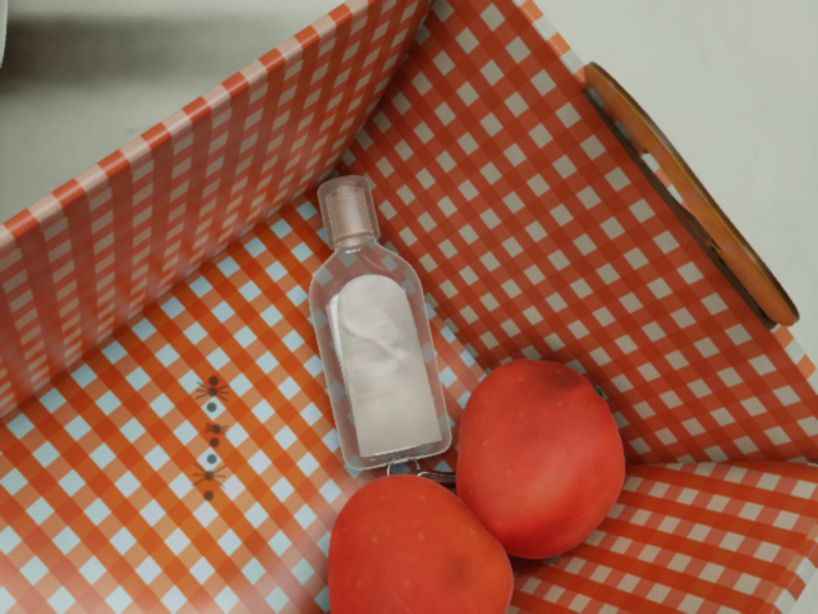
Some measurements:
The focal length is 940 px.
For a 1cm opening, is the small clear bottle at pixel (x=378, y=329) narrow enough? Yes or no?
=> No.
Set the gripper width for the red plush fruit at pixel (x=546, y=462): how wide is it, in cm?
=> Approximately 5.0cm.
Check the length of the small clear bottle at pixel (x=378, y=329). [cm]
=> Approximately 7.0cm.
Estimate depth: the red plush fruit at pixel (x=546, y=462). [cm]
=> Approximately 25.0cm.
